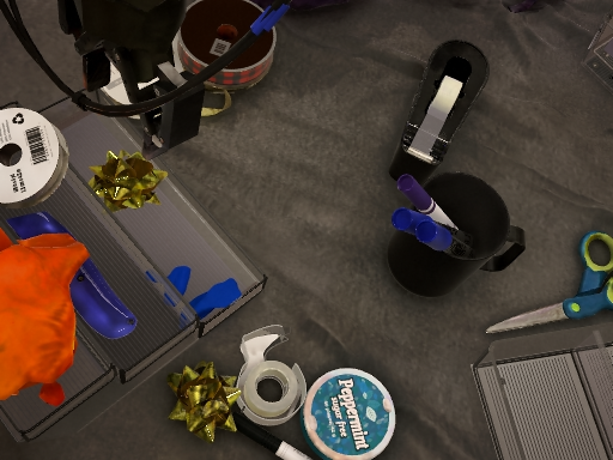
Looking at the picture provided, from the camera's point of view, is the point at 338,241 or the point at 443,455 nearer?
the point at 443,455

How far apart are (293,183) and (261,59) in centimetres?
12.7

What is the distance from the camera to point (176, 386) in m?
0.571

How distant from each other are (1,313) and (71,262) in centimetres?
6.3

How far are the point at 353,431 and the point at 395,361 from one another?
0.082 meters

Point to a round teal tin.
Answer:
(331, 421)

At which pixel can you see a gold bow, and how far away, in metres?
(123, 185), 0.632 metres

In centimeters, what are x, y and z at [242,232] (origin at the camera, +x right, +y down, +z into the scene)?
(-6.0, 0.3, 66.9)

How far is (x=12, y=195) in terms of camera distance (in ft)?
1.876

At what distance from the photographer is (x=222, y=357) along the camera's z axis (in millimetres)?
612

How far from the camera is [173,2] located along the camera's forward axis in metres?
0.448

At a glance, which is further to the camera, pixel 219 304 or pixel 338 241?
pixel 338 241

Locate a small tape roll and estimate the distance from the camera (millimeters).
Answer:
(291, 380), 591 millimeters

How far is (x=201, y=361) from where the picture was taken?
0.601 meters

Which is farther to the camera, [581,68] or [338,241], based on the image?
[581,68]

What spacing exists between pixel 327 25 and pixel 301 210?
9.40 inches

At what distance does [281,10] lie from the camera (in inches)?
15.18

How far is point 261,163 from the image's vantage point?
27.71 inches

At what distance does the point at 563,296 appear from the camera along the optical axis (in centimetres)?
69.5

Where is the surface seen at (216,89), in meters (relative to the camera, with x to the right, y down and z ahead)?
(-0.093, -0.144, 0.727)
